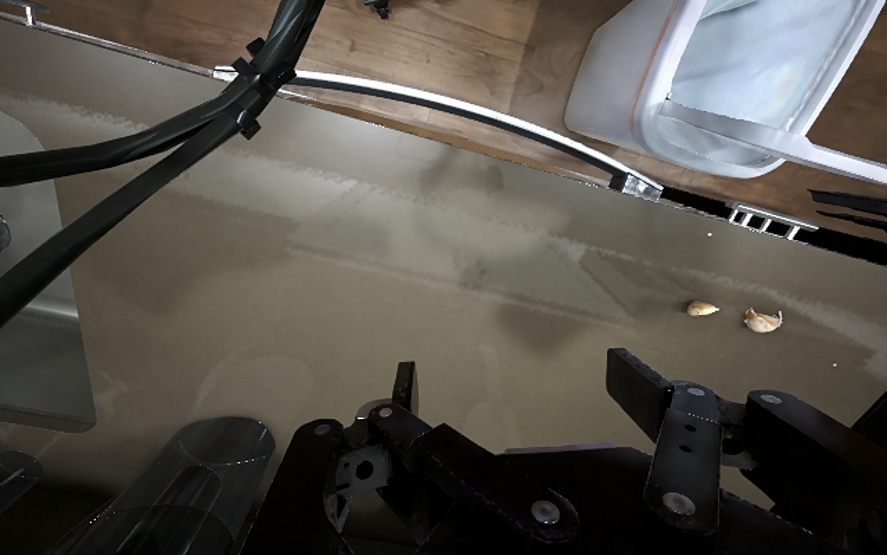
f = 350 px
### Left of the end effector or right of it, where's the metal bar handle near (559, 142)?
right

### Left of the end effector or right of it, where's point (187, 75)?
left

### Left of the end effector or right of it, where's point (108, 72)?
left

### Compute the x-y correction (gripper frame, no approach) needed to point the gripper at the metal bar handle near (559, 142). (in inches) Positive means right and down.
4.7, -5.9

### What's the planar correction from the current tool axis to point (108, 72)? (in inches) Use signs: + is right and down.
-12.6, -7.4

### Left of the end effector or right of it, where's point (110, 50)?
left

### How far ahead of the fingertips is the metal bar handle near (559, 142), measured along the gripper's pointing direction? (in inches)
11.2

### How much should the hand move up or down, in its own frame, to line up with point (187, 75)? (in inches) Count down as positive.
-7.4

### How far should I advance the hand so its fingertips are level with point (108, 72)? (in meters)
0.186

